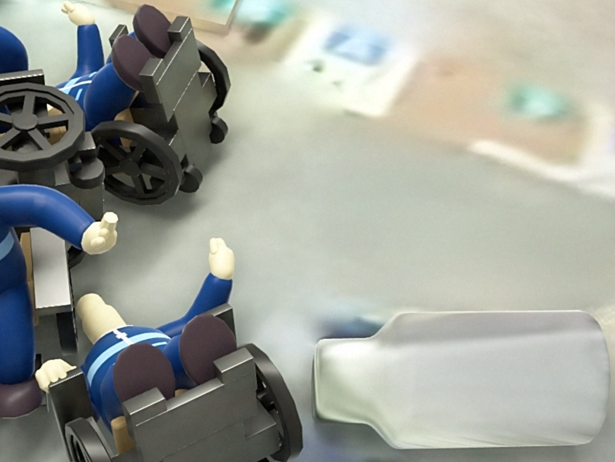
distance from camera to the spot at pixel (281, 385)? [mm]

190

Quick one: depth of the spot at pixel (71, 194)? [mm]

221

How far is the bottle @ (451, 391) from me, looking through this camera? [mm]

200

